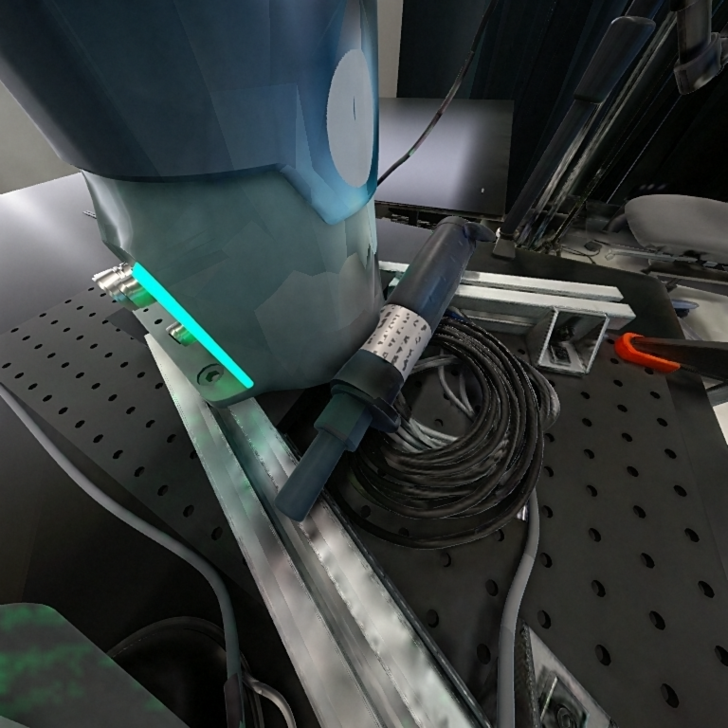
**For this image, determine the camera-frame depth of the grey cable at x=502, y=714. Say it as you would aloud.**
Seven centimetres

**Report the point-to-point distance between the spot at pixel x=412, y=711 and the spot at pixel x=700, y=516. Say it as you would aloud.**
Twenty centimetres

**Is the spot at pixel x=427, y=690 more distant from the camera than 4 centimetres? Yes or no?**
Yes

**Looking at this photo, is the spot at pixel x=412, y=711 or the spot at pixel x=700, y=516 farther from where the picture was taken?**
The spot at pixel x=700, y=516

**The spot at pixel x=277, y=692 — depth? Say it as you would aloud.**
Ten centimetres

